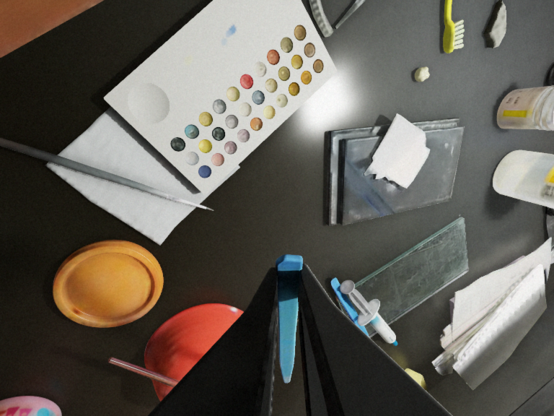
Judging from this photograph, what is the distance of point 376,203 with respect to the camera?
0.279m

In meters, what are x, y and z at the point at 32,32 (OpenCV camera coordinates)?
(-0.147, -0.106, 0.160)

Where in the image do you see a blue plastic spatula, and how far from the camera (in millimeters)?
(286, 341), 143 millimeters

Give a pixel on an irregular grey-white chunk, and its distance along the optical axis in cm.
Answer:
(496, 24), 25.8 cm

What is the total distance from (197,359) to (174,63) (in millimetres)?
233

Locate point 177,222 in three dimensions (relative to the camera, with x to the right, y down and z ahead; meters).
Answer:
(-0.084, 0.012, 0.227)

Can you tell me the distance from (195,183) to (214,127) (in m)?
0.046

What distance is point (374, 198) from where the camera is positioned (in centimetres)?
27.6

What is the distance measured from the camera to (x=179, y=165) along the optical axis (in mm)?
203

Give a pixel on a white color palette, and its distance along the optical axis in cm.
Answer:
(179, 103), 18.9 cm

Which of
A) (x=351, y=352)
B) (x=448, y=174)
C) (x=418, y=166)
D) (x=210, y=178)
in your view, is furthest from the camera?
(x=448, y=174)

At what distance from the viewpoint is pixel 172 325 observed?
25.3 centimetres

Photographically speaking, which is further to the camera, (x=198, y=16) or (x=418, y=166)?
(x=418, y=166)

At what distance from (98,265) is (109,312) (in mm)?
47

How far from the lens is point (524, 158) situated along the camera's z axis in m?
0.321

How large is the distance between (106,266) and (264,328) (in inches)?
7.92

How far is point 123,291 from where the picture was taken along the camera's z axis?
8.97 inches

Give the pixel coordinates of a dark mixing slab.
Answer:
(361, 150)

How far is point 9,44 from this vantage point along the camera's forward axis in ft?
0.520

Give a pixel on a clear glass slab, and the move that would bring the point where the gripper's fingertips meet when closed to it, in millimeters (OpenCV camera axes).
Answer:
(420,271), offset (188, 56, 245)

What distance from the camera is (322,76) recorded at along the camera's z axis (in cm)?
21.8

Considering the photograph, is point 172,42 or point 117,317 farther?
point 117,317
